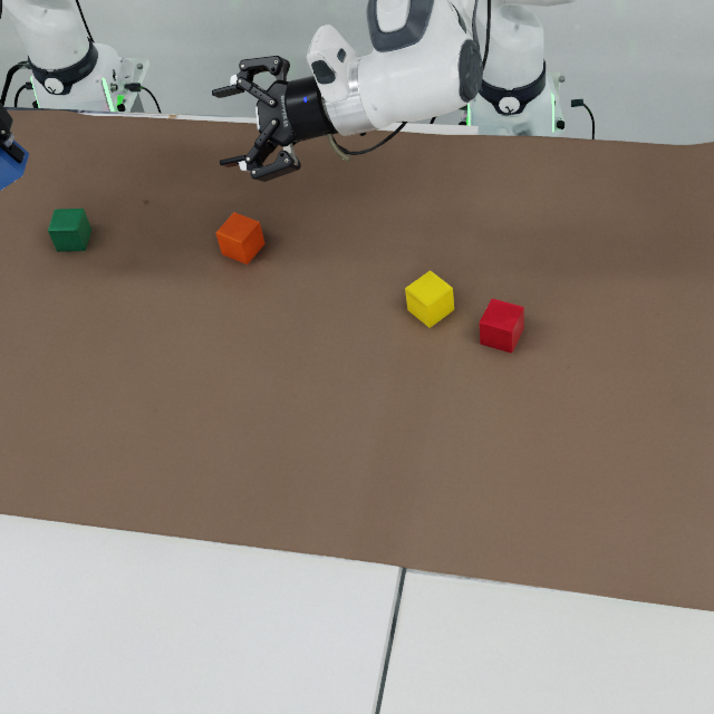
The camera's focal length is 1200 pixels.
the orange block at pixel 237,240 grasp width	0.07 meters
est. distance the red block at pixel 509,318 to the orange block at pixel 237,240	0.44 meters
Euclidean distance the green block at pixel 73,232 to the yellow block at pixel 434,297	0.59 meters
